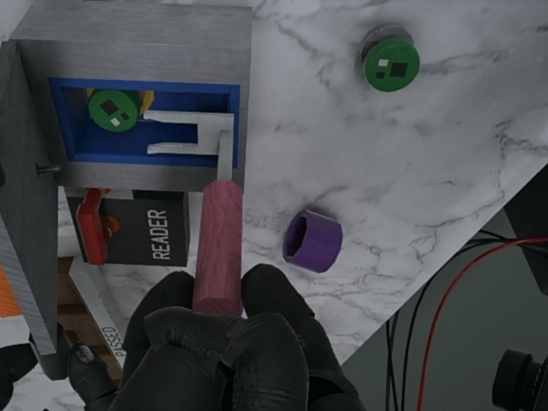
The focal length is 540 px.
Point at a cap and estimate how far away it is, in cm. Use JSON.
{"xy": [315, 246], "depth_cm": 41.1}
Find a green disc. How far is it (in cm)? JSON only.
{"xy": [400, 62], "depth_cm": 31.2}
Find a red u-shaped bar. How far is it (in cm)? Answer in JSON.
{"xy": [97, 252], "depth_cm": 37.9}
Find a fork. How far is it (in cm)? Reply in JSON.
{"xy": [226, 287], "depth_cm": 21.1}
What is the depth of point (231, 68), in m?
0.293
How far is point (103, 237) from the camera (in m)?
0.383
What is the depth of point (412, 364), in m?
2.001
